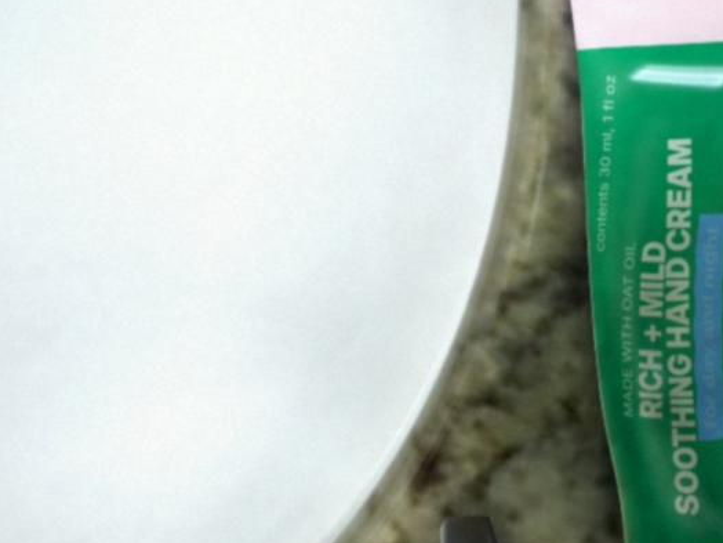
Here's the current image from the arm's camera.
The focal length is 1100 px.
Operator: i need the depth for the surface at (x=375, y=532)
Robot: The surface at (x=375, y=532) sits about 17.7 cm away.
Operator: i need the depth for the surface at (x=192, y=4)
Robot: 29.5 cm or so.
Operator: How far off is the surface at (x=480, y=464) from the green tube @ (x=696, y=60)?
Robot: My estimate is 7.0 cm.
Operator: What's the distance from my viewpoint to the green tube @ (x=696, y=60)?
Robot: I'd say 14.9 cm.
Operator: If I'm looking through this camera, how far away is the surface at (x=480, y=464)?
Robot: 17.3 cm or so.
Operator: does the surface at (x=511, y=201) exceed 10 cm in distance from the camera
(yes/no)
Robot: yes
